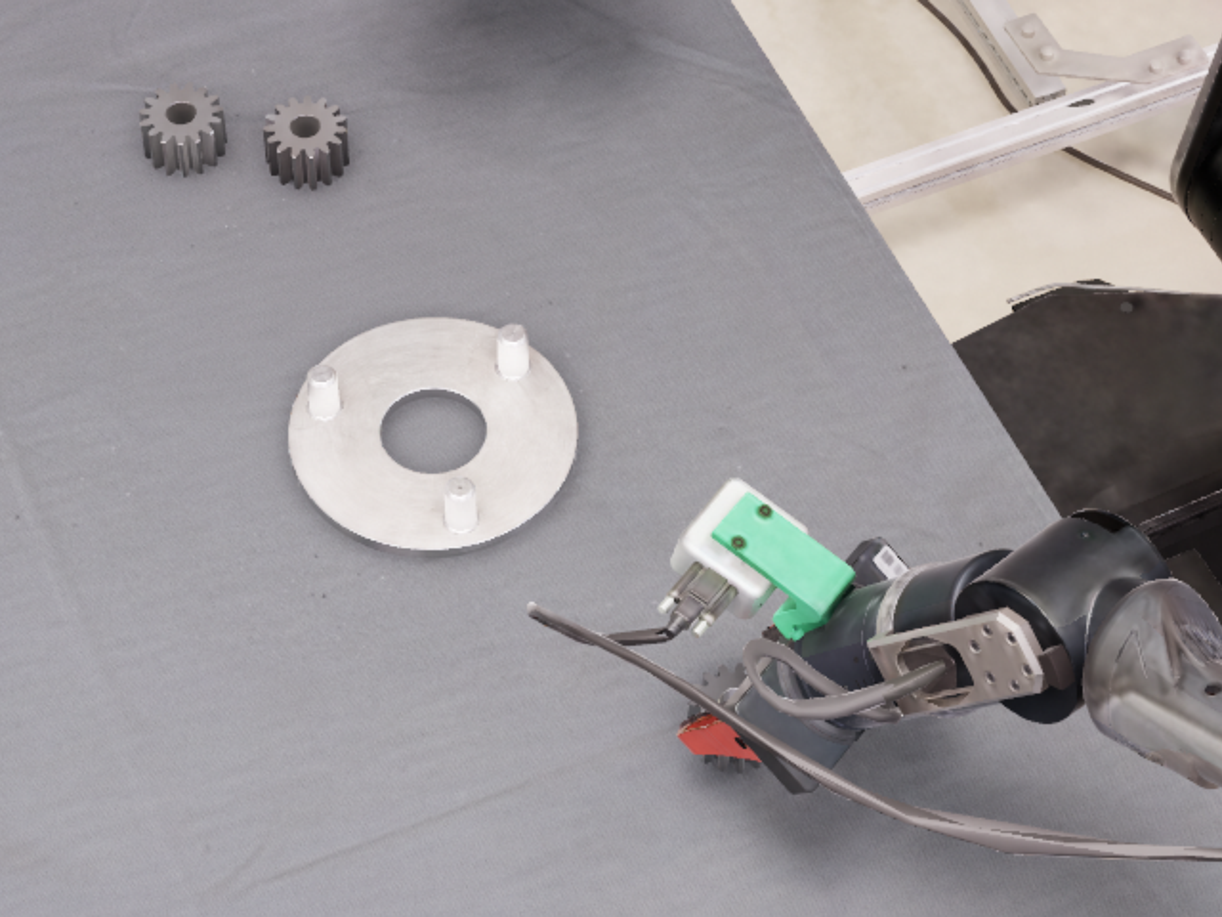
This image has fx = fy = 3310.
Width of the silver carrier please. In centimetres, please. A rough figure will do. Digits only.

14

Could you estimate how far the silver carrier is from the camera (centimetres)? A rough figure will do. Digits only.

158

